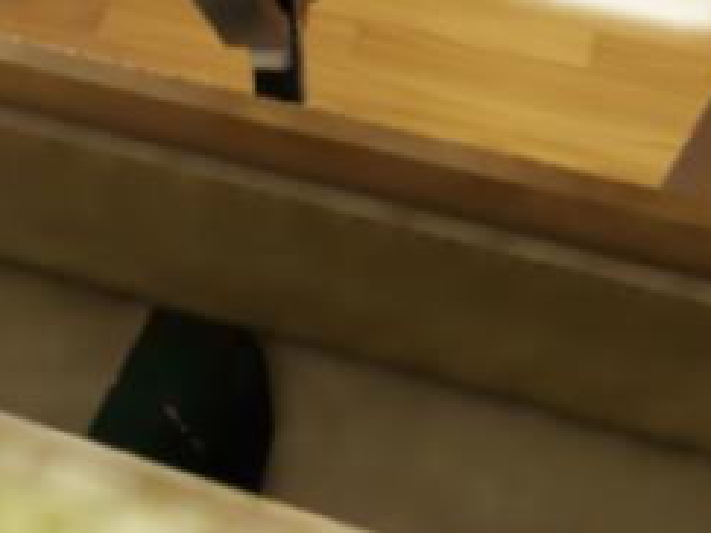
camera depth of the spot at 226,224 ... 52.4 cm
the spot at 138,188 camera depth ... 51.5 cm
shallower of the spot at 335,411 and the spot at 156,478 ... the spot at 156,478
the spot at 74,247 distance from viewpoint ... 60.4 cm
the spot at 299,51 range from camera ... 47.9 cm
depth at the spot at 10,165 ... 53.0 cm
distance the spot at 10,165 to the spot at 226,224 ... 11.4 cm
